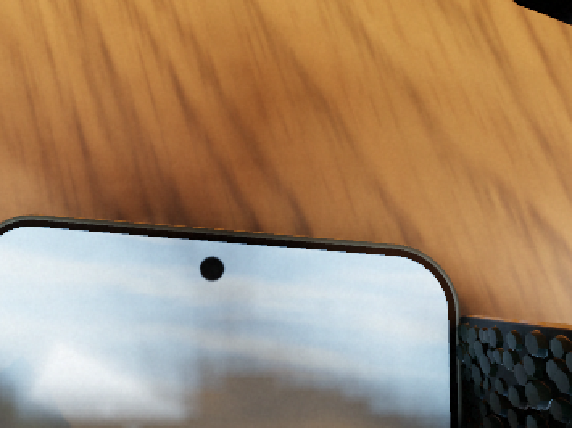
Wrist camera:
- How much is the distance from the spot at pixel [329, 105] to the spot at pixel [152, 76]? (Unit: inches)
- 1.3 inches or so.
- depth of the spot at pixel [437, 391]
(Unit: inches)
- Roughly 3.8 inches from the viewpoint.
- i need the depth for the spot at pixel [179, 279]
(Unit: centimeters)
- The depth is 9.5 centimeters.
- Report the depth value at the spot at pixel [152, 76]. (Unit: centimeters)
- 11.5 centimeters, roughly.
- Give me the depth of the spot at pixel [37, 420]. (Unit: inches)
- Looks like 3.5 inches.
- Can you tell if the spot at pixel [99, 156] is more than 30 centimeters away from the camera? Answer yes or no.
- no
